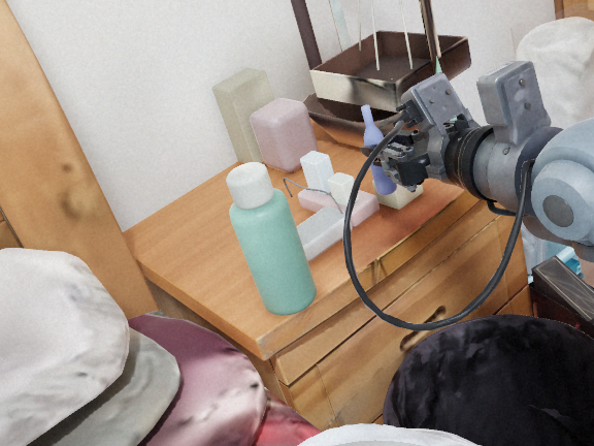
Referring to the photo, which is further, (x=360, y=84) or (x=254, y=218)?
(x=360, y=84)

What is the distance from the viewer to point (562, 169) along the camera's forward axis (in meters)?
0.526

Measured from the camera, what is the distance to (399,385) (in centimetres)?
91.0

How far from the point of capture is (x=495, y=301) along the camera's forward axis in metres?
1.048

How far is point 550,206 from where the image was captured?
54.0 cm

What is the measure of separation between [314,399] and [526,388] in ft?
1.023

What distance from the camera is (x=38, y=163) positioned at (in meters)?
0.839

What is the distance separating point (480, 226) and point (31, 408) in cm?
61.4

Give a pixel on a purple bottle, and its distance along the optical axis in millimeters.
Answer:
[370,129], 790 millimeters

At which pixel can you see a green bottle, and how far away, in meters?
(272, 273), 0.760 meters

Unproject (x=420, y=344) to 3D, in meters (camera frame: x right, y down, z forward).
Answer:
(0.162, 0.159, 0.953)

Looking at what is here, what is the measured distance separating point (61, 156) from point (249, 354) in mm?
330

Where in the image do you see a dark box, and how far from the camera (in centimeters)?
(568, 288), 106.4 centimeters

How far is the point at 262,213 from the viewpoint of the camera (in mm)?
728

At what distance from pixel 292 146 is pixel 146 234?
0.248m

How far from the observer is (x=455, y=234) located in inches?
37.35

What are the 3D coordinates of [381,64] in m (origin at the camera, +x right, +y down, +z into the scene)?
(0.131, -0.248, 1.134)

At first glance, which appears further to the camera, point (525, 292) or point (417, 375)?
point (525, 292)

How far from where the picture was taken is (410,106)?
668 millimetres

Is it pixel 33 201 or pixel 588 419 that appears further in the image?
pixel 588 419
